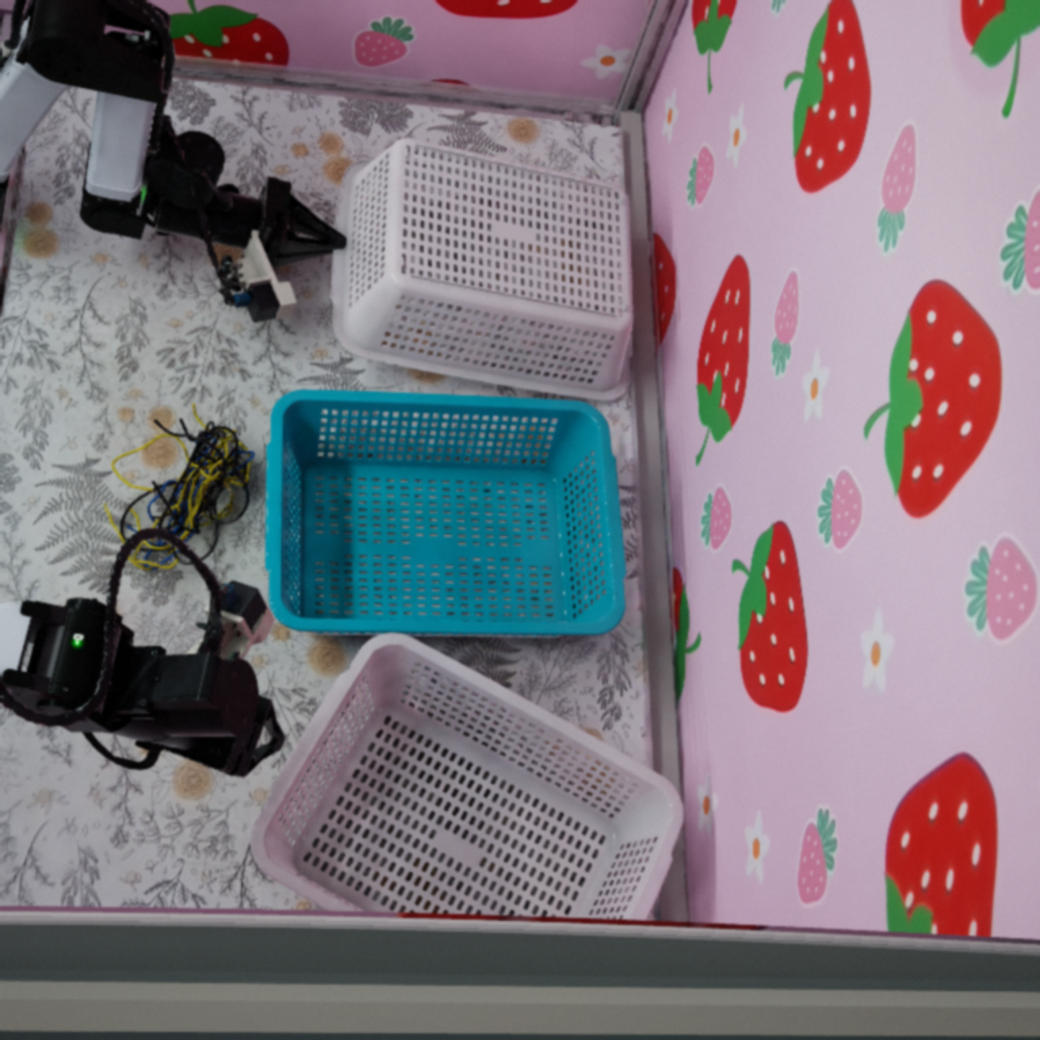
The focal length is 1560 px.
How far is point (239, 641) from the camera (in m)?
1.293
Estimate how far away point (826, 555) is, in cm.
129.7
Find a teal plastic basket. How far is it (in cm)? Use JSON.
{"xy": [569, 447], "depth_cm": 169.0}
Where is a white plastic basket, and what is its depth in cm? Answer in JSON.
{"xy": [367, 320], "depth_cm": 167.1}
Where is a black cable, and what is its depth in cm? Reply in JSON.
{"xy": [206, 455], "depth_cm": 158.6}
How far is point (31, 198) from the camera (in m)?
1.762
